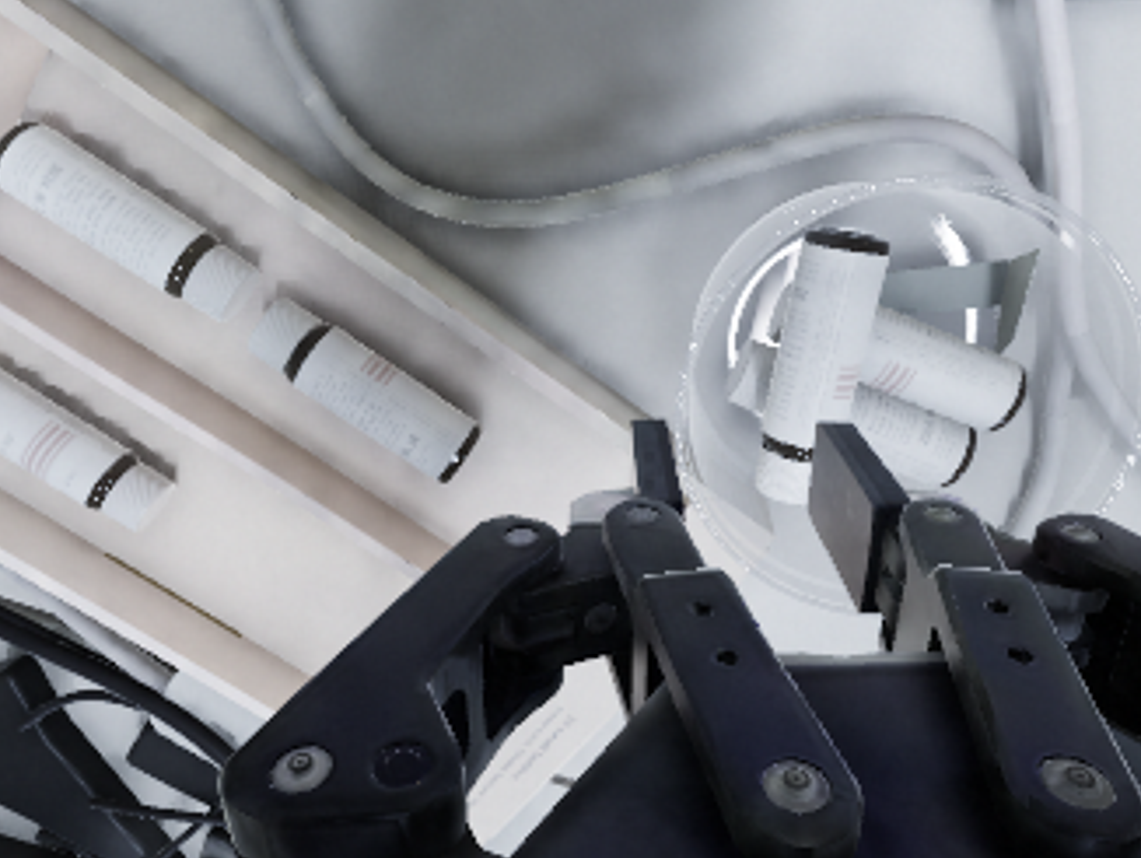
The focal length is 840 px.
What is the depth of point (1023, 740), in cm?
8.0
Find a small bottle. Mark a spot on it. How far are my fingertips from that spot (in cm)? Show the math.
Where the fingertips would meet: pixel (741, 461), depth ~ 17.5 cm
Small bottle: pixel (813, 386), depth ~ 23.3 cm
Forward = object depth - fingertip depth = 23.3 - 17.5 = 5.8 cm
Right of the fingertips ~ 3.1 cm
Down from the fingertips ~ -1.9 cm
Total distance = sqrt(forward**2 + right**2 + down**2) = sqrt(5.8**2 + 3.1**2 + (-1.9)**2) = 6.8 cm
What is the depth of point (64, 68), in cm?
26.1
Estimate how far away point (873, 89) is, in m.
0.247
